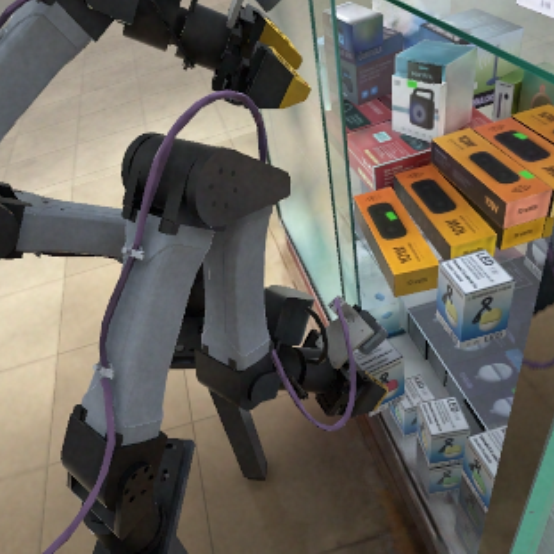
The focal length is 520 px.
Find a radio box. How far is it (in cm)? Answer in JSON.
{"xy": [417, 88], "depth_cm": 84.2}
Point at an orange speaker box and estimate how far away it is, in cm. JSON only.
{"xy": [462, 157], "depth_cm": 78.5}
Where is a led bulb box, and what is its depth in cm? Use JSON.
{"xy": [444, 442], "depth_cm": 77.6}
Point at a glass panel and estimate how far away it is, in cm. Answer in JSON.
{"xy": [344, 212], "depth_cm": 82.5}
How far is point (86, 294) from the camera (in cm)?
166.4
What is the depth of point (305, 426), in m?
1.14
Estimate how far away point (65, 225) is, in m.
0.57
